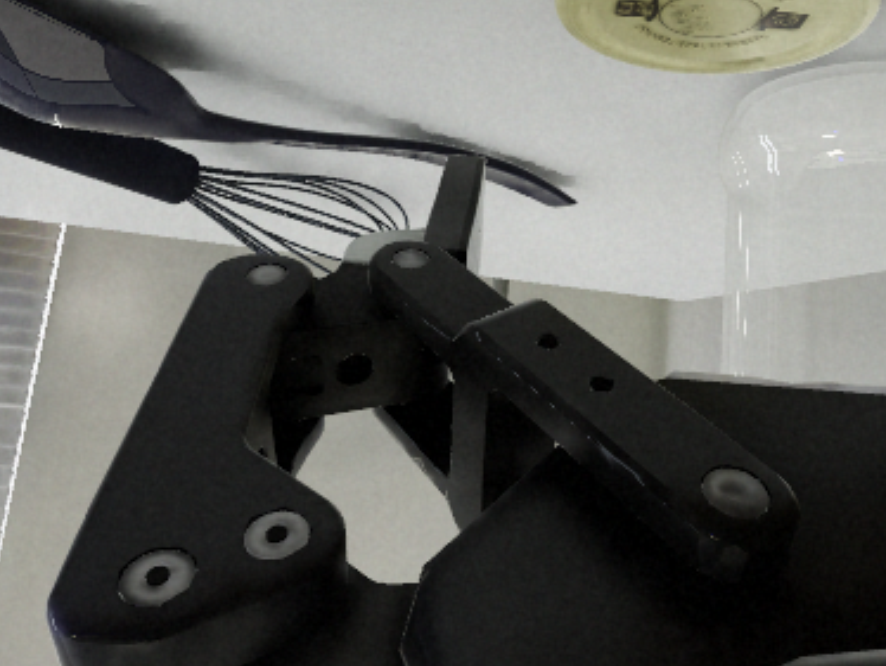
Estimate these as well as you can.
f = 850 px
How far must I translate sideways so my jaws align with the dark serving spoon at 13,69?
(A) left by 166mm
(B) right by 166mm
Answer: (A)
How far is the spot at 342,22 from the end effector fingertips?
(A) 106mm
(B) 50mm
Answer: (A)
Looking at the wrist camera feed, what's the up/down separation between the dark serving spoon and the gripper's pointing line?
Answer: Up by 9mm
